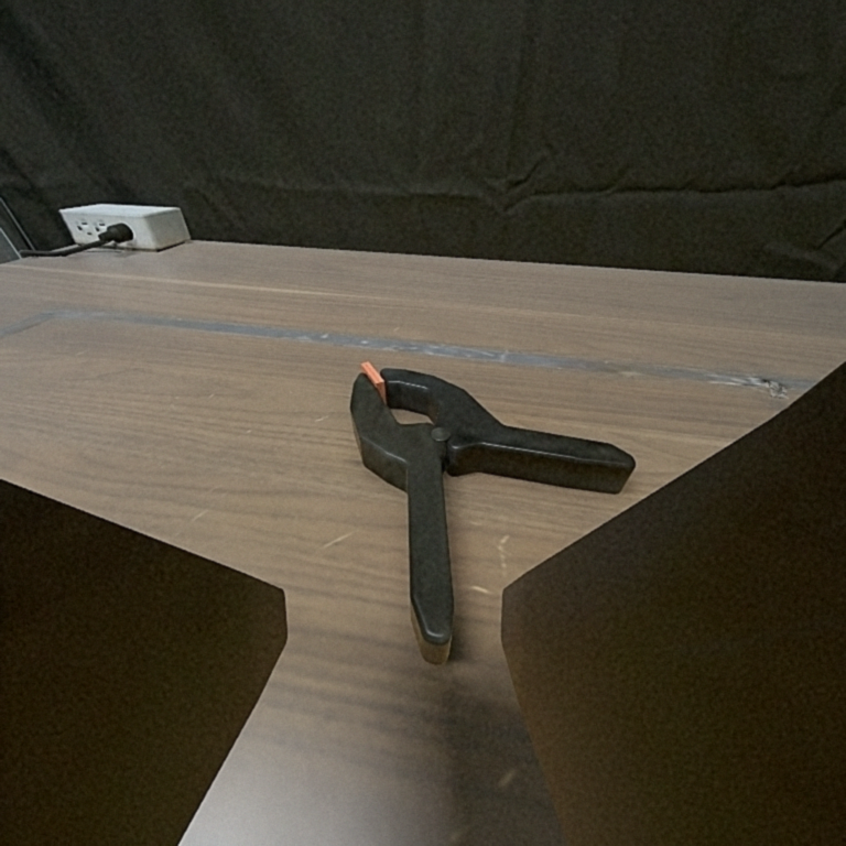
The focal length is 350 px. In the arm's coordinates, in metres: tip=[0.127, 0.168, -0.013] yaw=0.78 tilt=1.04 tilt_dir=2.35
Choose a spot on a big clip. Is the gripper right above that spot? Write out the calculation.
Big clip: at (408, 458)
Spot straight below the gripper: (403, 696)
Offset right in the image: about -0.001 m
Offset up in the image: about 0.084 m
Image right, in the arm's axes = (cos(yaw), sin(yaw)) = (cos(0.78), sin(0.78)) = (0.711, 0.703)
Image up, in the arm's axes = (-sin(yaw), cos(yaw)) = (-0.703, 0.711)
Move = offset right * image right + offset up * image up = -0.001 * (0.711, 0.703) + 0.084 * (-0.703, 0.711) = (-0.060, 0.059) m
New position = tip + move = (0.127, 0.168) + (-0.060, 0.059) = (0.067, 0.227) m
Distance to move = sqrt((-0.060)^2 + 0.059^2) = 0.084 m
Lined up (within 0.02 m)? 0.084 >= 0.02, so no
